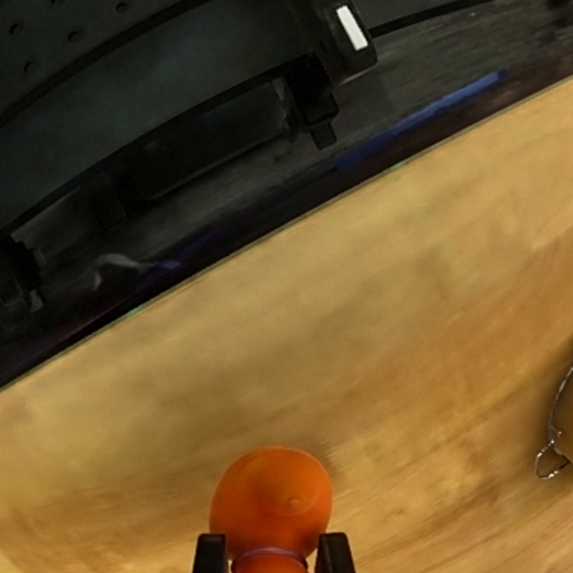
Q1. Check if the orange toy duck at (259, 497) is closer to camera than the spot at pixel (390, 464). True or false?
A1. true

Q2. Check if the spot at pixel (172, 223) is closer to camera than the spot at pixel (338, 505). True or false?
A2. false

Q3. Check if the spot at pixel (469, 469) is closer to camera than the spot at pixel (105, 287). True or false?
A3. true

